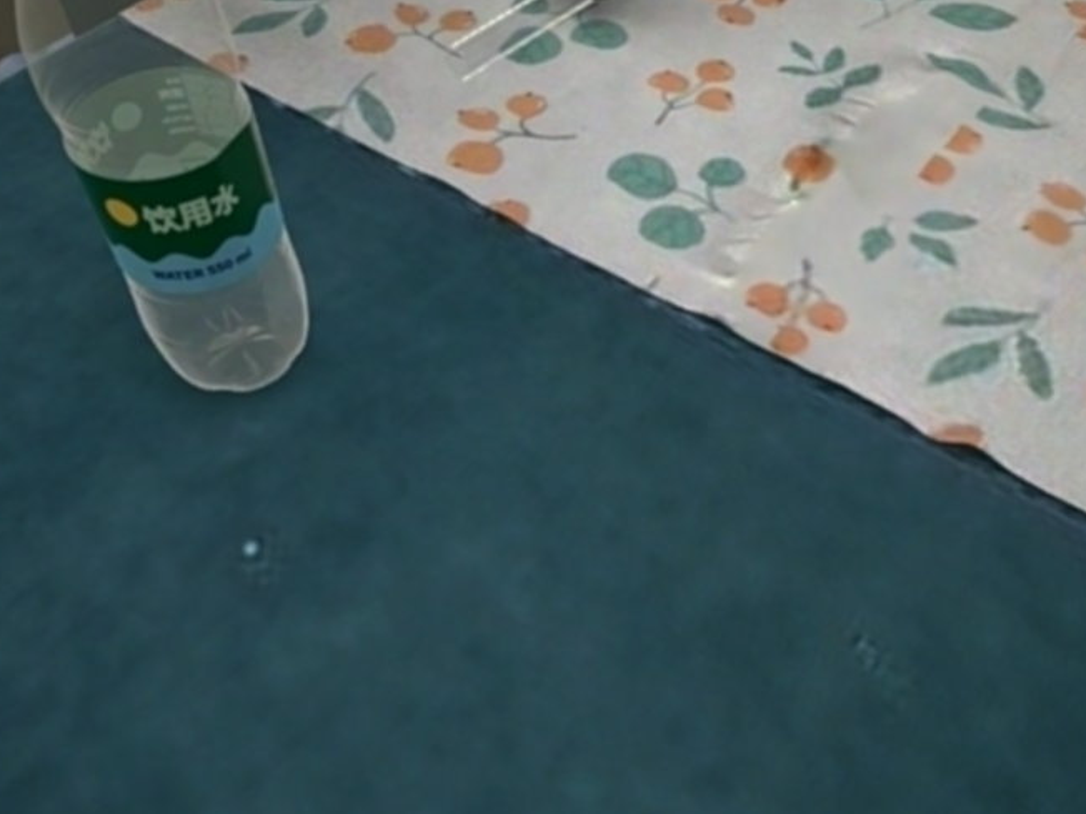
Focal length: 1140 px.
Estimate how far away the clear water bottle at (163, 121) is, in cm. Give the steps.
Actual size ≈ 6.2 cm
Endpoints: (70, 159), (243, 89)
Size in pixels = √((243 - 70)² + (159 - 89)²) = 187 px
Distance = focal length × actual size / size in pixels = 1140 × 6.2 / 187 = 37.8 cm
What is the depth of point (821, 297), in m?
0.507
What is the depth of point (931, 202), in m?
0.551
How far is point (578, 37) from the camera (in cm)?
64.0
